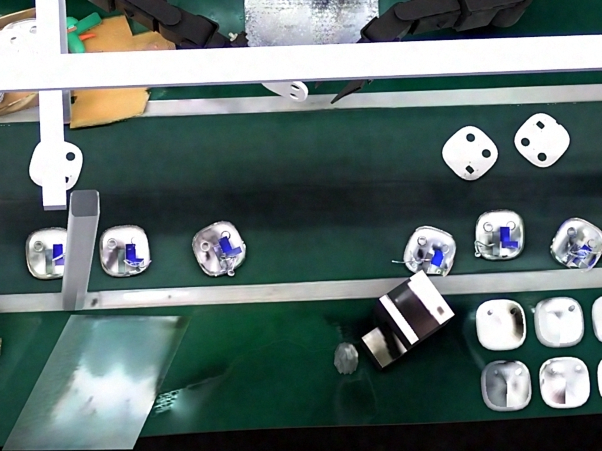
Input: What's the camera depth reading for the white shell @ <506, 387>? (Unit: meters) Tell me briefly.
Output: 4.59 metres, roughly.
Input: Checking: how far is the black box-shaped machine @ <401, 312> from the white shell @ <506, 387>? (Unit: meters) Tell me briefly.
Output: Estimated: 0.31 metres.
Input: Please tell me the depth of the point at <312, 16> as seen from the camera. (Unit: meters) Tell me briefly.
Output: The depth is 4.76 metres.
